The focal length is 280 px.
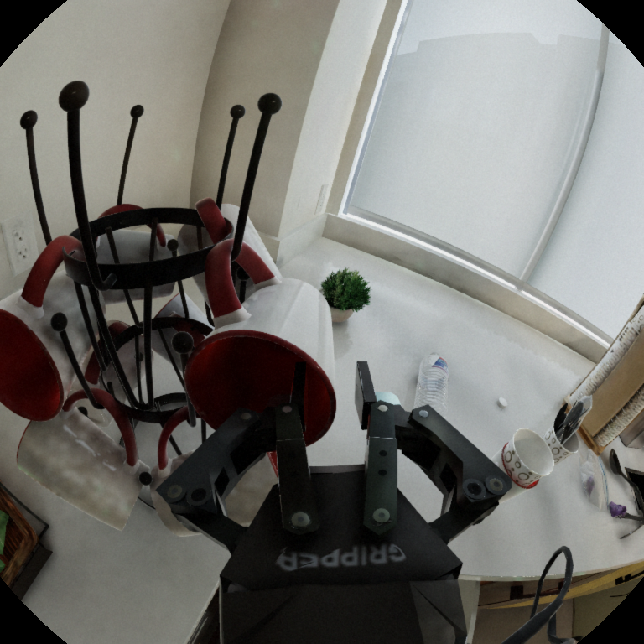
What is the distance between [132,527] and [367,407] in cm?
34.9

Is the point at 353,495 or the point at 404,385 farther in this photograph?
the point at 404,385

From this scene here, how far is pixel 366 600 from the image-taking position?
0.134ft

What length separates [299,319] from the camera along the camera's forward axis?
0.522 ft

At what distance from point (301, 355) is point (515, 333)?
111.5 centimetres

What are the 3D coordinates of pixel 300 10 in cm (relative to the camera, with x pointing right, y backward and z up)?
(-5.4, -40.0, 79.0)

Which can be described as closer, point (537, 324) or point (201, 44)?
point (201, 44)

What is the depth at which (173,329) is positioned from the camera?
0.31 m

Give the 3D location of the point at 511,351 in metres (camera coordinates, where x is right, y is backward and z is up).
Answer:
(0.641, -0.809, -0.101)

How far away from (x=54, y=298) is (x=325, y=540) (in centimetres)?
21.6

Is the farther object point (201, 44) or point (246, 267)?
point (201, 44)

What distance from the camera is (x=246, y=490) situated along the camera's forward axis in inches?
6.99

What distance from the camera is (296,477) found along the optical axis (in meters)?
0.09

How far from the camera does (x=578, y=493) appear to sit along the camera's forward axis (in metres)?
0.38

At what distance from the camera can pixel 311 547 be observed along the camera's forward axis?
6.9 centimetres

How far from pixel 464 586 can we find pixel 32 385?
0.69m

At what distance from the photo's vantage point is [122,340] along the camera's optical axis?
24.4 centimetres

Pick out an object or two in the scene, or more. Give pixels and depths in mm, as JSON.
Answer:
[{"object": "paper cup", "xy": [539, 462], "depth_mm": 315}, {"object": "green plant", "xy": [340, 296], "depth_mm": 618}, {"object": "black mug tree", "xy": [88, 233], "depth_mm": 84}]
